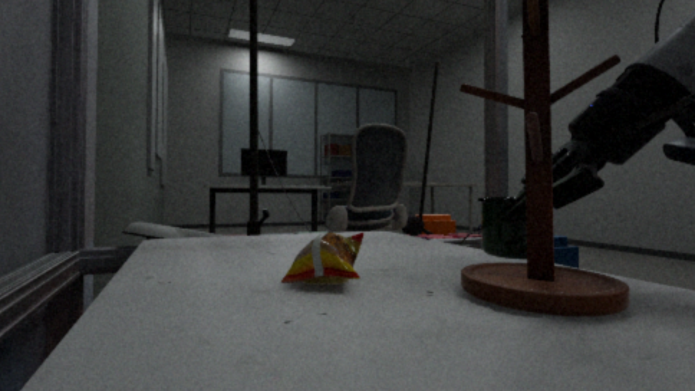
Question: what is distance between the brown wooden mug tree near (540, 275) and the green mug near (494, 240)
[cm]
Answer: 13.4 centimetres

Question: Find out if the green mug near (494, 240) is farther than 100 centimetres from the camera
Write 1 for yes and 0 for no.
Answer: 0

Question: Distance of the surface at (20, 368) relative to the chair near (375, 155) (cm)?
Answer: 166.8 centimetres

Question: Please report the distance between the lens and the chair near (375, 155). [cm]
Answer: 207.7 centimetres

Question: The brown wooden mug tree near (540, 275): less than 20 centimetres from camera? Write 1 for yes and 0 for no.
Answer: 0

Question: What distance separates the surface at (20, 368) from the camera (cm)?
Answer: 71.8 centimetres

Question: Of the surface at (378, 278) and the surface at (504, 344), which one is farther from the camera?
Answer: the surface at (378, 278)

